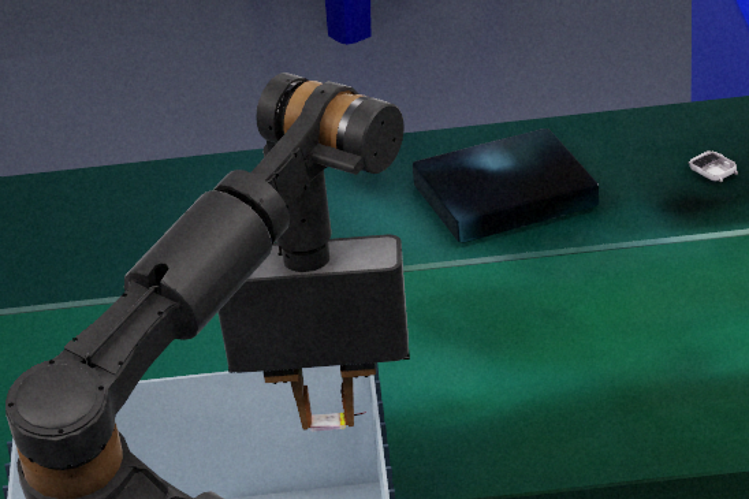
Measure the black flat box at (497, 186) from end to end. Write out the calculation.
Physical size ≈ 16.5 cm
Opposite edges: (429, 204), (581, 165)
Apparent size = sqrt((581 - 429)^2 + (204 - 165)^2) = 157 px
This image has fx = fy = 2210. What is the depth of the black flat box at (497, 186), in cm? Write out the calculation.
Depth = focal length * physical size / apparent size = 2210 * 16.5 / 157 = 232.3 cm
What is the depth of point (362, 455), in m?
1.93
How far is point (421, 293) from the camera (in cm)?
219.4
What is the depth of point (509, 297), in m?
2.18
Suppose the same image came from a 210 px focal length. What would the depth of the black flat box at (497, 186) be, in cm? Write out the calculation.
Depth = focal length * physical size / apparent size = 210 * 16.5 / 157 = 22.1 cm
